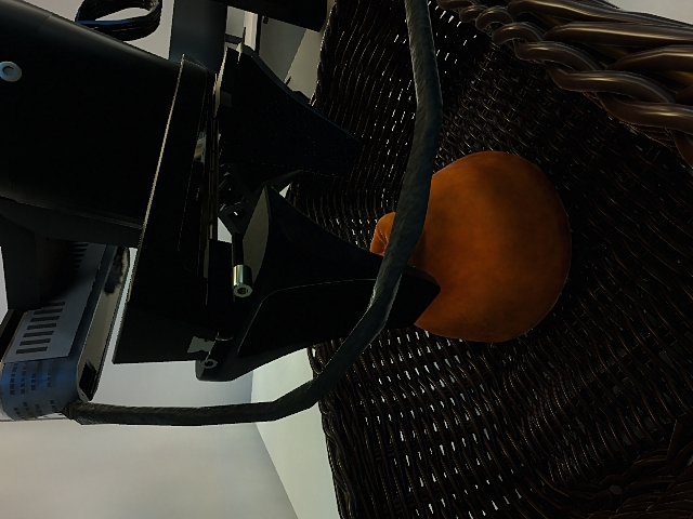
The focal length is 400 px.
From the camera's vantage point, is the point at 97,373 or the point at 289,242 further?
the point at 97,373

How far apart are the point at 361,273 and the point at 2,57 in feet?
0.34

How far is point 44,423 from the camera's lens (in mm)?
931

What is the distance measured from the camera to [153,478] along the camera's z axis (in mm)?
692

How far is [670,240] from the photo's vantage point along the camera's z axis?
0.432 feet

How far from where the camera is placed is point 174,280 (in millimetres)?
85

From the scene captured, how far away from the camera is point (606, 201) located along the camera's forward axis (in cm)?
15.7

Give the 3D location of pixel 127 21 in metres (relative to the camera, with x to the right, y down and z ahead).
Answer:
(-0.075, -0.082, 0.138)

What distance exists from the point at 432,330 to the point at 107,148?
146mm

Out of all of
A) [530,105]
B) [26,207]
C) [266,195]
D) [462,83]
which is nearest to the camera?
[266,195]

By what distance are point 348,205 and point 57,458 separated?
2.642 feet

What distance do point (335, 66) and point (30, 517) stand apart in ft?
2.35

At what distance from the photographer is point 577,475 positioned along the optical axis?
16.4 centimetres

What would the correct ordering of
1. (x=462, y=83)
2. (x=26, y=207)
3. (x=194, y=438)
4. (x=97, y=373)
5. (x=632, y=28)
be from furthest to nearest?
(x=194, y=438)
(x=462, y=83)
(x=97, y=373)
(x=26, y=207)
(x=632, y=28)

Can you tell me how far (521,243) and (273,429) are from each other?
731mm

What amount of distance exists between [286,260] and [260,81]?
0.413 feet

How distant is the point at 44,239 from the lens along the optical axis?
0.472 feet

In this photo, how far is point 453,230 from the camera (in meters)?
0.17

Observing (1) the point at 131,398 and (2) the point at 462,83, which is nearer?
(2) the point at 462,83

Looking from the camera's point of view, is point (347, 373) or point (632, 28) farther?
point (347, 373)

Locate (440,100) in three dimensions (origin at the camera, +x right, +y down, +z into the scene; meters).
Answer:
(0.020, -0.033, 0.084)

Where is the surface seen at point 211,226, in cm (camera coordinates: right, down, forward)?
(-3.9, -1.0, 11.7)

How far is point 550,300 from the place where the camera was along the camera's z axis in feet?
0.53
